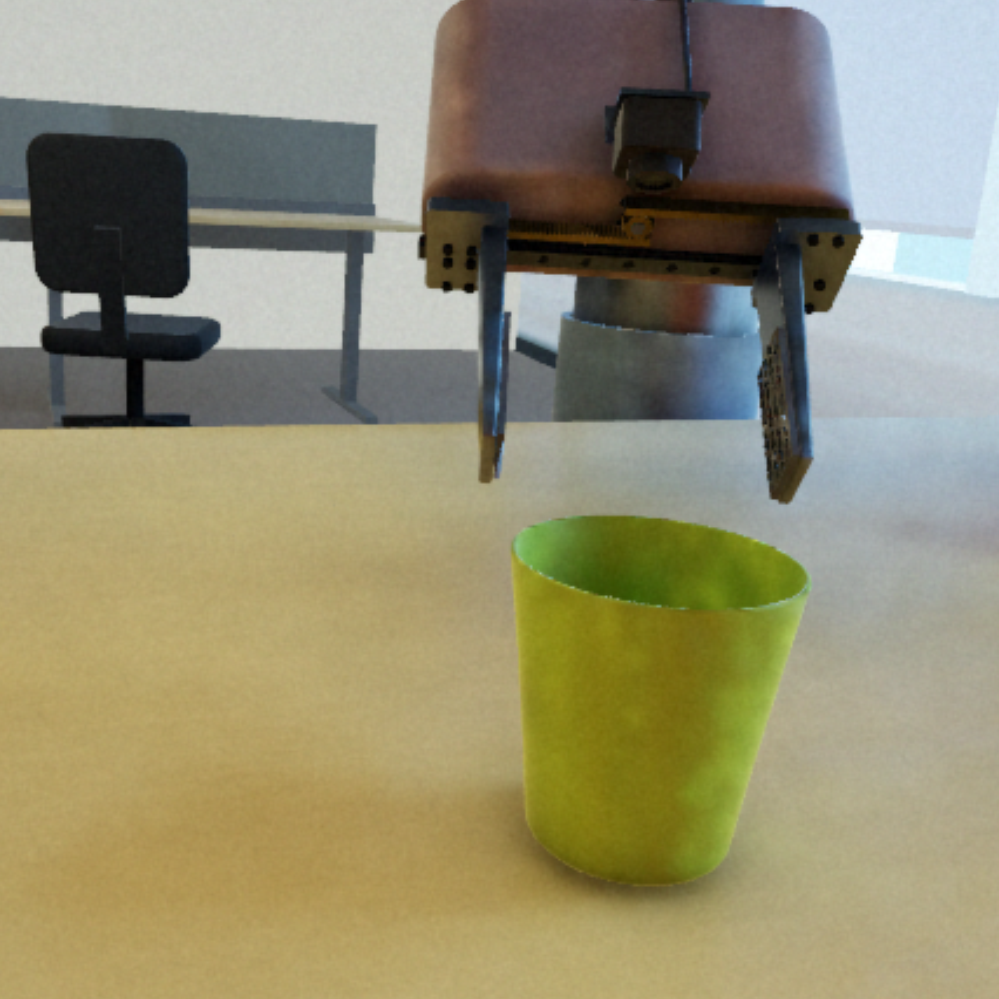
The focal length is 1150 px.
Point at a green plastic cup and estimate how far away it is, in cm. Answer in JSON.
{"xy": [685, 617], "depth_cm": 26.1}
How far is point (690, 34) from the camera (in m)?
0.418
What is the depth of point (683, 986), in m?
0.258
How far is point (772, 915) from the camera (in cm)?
28.5
